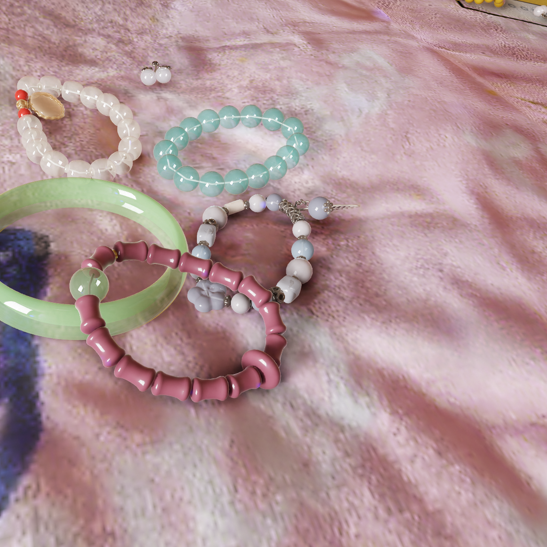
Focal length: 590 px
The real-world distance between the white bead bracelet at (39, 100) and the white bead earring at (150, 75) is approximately 5.8 cm.
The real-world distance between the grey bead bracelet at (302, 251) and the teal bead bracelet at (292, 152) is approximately 6.5 cm.
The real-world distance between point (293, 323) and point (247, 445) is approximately 5.2 cm.
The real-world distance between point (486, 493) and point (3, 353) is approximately 14.9 cm.
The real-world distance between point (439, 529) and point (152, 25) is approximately 30.3 cm.
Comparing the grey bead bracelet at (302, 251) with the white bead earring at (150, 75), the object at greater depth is the white bead earring.
